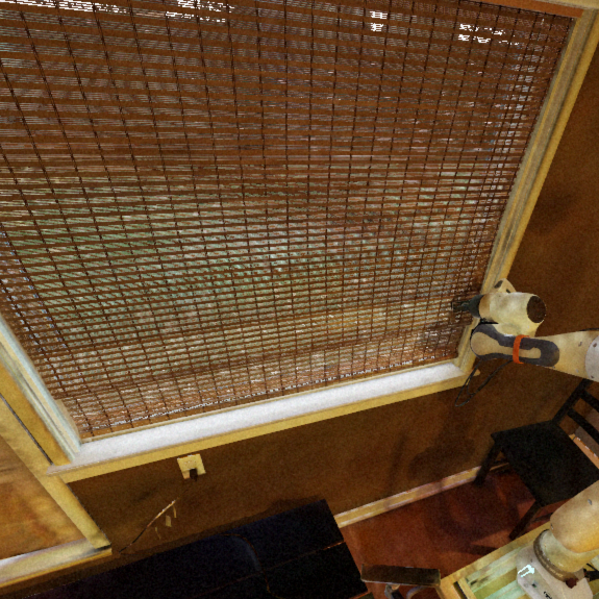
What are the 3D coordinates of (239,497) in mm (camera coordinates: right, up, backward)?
(-228, -829, -1438)

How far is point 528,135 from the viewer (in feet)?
3.341

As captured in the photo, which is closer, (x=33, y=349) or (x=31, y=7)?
(x=31, y=7)

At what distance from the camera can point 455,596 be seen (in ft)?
2.825

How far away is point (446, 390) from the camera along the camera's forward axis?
57.32 inches

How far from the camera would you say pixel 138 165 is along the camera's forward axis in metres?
0.854

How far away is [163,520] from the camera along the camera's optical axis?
1379 mm

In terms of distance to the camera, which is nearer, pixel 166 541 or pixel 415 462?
pixel 166 541

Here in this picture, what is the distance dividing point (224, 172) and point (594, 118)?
0.989 meters

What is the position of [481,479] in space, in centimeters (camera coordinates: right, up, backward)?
(110.0, -109.1, -190.3)

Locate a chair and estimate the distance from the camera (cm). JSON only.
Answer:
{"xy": [559, 476], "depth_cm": 150.3}

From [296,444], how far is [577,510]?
0.938 metres

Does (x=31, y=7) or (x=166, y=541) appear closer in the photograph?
(x=31, y=7)

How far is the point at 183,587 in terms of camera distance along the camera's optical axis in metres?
1.220

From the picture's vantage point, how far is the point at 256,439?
129.0 cm

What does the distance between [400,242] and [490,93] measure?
0.397 metres

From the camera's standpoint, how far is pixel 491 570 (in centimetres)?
89.7

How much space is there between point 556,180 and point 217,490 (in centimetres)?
155.6
